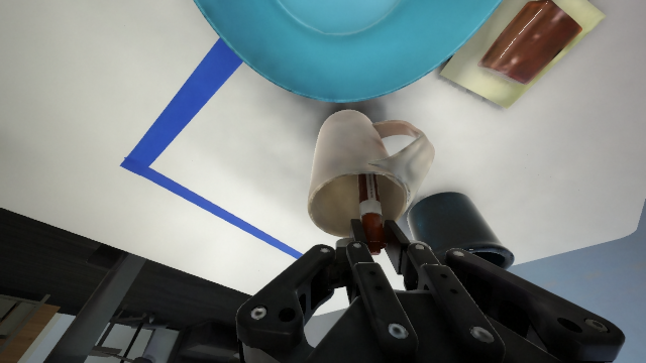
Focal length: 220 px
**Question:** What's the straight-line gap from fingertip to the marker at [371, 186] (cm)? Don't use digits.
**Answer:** Four centimetres.

